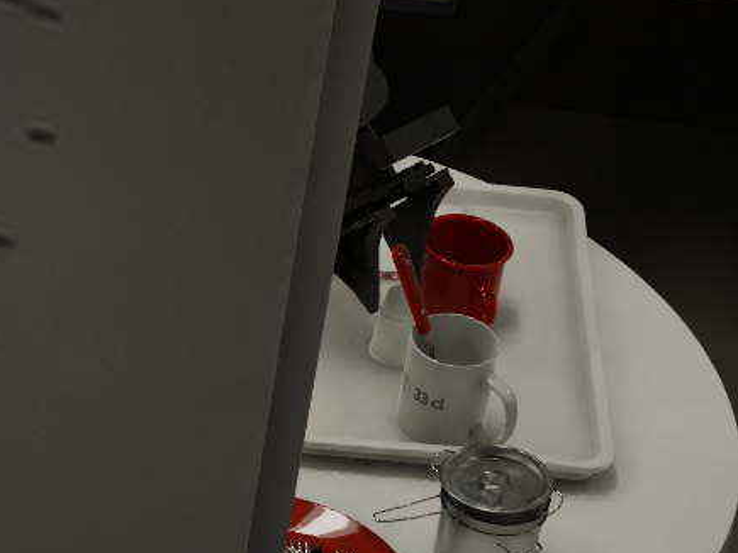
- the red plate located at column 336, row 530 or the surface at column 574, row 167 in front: The red plate located at column 336, row 530.
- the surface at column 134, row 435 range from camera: 192 cm.
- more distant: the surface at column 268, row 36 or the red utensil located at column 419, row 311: The red utensil located at column 419, row 311.
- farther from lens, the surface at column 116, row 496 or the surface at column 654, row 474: The surface at column 654, row 474.
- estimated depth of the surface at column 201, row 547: 197 cm.
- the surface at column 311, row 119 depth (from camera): 181 cm.
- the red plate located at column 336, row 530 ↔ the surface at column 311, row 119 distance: 131 cm.
